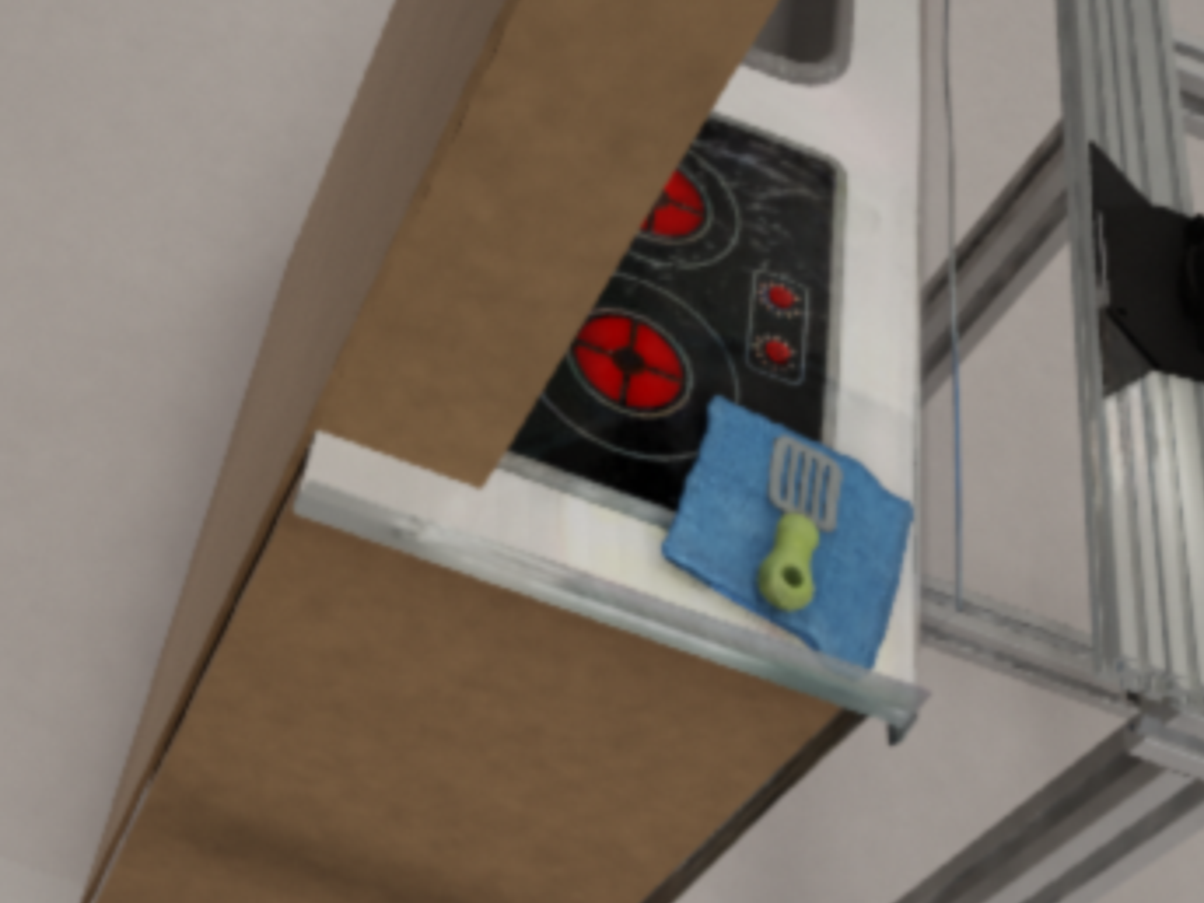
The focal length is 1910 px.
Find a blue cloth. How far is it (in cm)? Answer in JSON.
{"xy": [855, 593], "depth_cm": 81.6}
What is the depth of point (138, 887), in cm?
111.0
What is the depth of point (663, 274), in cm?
90.5
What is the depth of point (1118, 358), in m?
0.882
